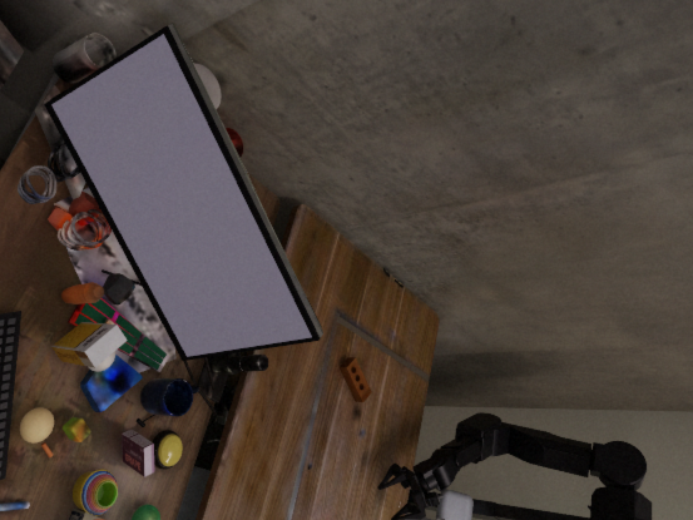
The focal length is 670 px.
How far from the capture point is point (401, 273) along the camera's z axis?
7.095 ft

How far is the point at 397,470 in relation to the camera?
1.91 m

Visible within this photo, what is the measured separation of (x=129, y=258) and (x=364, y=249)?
883 millimetres

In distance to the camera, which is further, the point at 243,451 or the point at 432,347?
the point at 432,347

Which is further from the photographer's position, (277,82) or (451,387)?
(451,387)

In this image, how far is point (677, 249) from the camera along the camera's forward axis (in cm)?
176.0

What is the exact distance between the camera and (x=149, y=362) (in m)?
1.49

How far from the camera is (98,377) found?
137.1cm

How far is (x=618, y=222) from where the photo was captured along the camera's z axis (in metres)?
1.71

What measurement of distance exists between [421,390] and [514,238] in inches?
24.68

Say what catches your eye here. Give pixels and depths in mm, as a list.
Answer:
- sugar carton (80,341): 1272 mm
- blue block (100,389): 1372 mm

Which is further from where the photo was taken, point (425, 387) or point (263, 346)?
point (425, 387)

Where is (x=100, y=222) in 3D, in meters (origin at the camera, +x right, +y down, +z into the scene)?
(-0.528, -0.080, 1.379)

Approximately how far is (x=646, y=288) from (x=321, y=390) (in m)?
0.90

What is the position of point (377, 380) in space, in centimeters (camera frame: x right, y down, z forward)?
(8.4, 35.5, 205.5)

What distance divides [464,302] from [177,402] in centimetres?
106.9

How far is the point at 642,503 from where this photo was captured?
201.4 cm

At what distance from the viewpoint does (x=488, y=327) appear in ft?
7.74
